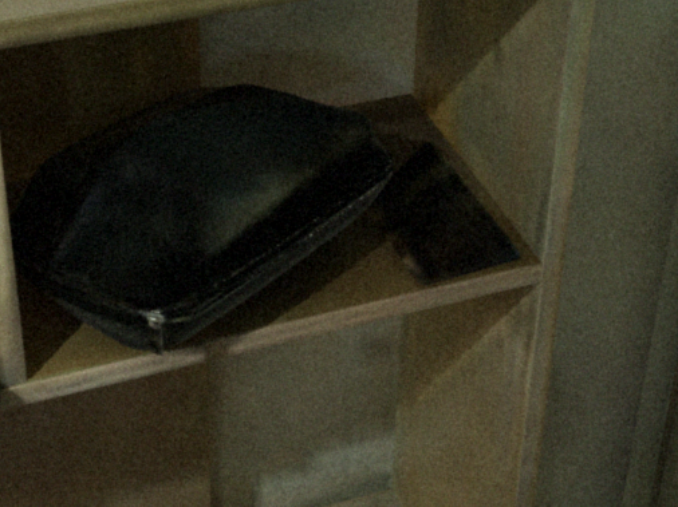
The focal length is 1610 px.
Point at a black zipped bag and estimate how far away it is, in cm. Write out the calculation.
Location: (202, 194)
Endpoints: (48, 295), (328, 105)
Apparent span = √((328 − 48)² + (295 − 105)²) = 338 px
Physical span ≈ 23.4 cm
Depth = focal length × physical span / apparent span = 1610 × 23.4 / 338 = 111.5 cm
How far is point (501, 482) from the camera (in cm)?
134.5
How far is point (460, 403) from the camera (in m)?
1.40
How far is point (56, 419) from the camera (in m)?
1.39
